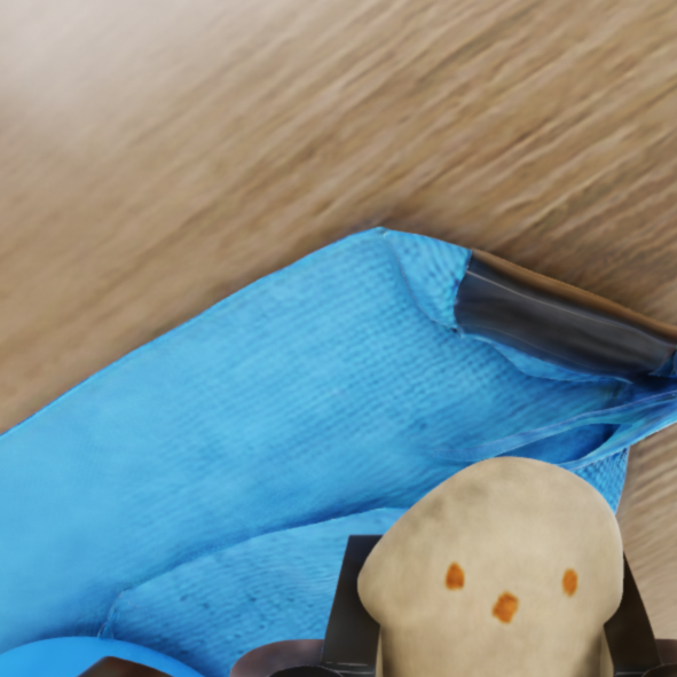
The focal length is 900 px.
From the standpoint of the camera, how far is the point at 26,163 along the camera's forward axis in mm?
207

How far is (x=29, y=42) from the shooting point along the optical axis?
0.20 m

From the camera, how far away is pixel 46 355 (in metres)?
0.22

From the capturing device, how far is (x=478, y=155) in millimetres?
195

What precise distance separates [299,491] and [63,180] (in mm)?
83

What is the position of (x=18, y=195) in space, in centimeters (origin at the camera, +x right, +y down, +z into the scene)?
(-6.7, -2.8, 20.9)

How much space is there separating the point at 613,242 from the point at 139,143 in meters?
0.10

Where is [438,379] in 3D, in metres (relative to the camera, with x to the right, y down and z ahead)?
(0.023, 0.010, 0.204)

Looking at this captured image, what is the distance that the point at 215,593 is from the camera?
22.1 centimetres

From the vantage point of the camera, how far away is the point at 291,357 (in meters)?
0.21

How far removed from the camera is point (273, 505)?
211 mm

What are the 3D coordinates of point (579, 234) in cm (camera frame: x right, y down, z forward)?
(5.3, -2.2, 19.6)

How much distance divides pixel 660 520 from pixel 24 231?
6.33 inches

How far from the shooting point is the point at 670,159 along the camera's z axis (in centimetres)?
19.0

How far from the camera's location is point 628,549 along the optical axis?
215 mm
